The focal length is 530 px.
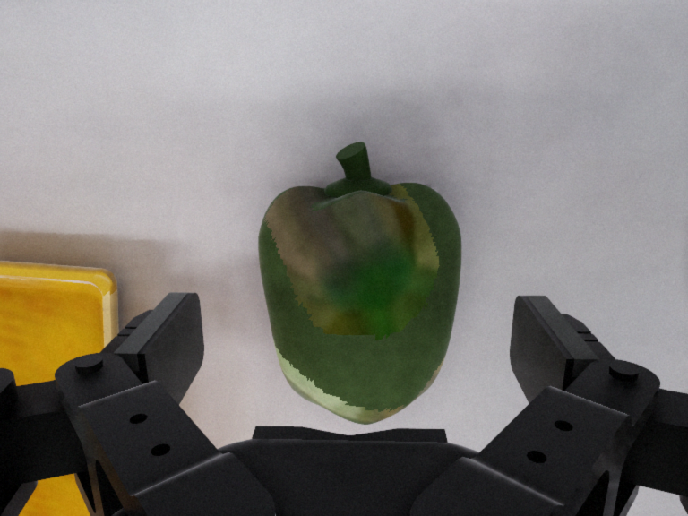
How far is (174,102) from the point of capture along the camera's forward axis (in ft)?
0.616

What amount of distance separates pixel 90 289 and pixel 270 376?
77 mm

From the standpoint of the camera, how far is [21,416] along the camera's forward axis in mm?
96

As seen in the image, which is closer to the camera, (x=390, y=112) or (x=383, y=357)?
(x=383, y=357)

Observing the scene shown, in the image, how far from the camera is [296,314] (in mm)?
156

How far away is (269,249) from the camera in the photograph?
158mm

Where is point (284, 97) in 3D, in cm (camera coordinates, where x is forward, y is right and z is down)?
(18.6, -2.1, -5.6)

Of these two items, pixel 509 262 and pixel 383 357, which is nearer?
pixel 383 357

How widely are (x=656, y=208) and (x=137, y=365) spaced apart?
0.181m

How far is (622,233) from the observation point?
196 mm

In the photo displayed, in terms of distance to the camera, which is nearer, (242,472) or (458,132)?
(242,472)

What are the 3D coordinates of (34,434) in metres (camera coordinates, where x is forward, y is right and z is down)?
(0.097, -0.057, 0.032)

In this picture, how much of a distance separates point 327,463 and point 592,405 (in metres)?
0.041

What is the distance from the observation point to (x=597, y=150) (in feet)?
0.616

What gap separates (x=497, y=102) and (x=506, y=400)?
118mm

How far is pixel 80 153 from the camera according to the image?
19.4cm

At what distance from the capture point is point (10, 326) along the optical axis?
213 mm
